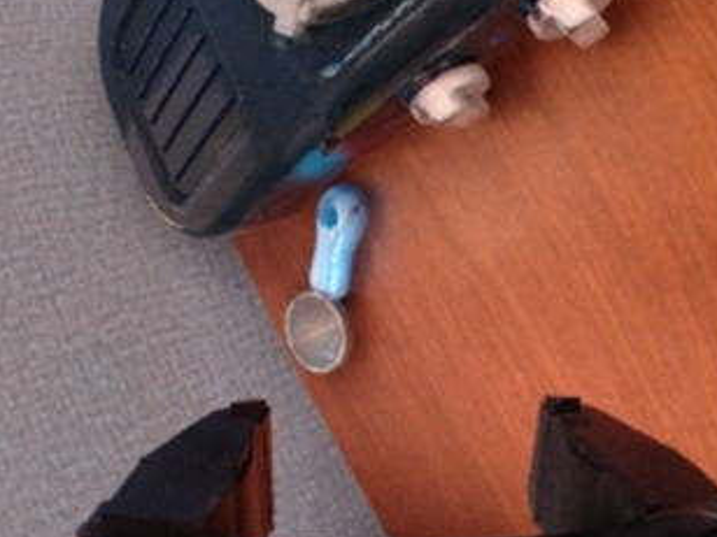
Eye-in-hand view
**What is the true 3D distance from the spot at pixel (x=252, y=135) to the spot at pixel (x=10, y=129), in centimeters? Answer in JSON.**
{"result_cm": 14.8}

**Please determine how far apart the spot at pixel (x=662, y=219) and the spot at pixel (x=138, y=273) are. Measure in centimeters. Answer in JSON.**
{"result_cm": 23.0}

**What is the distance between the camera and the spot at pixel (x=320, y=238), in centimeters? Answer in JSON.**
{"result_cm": 22.7}

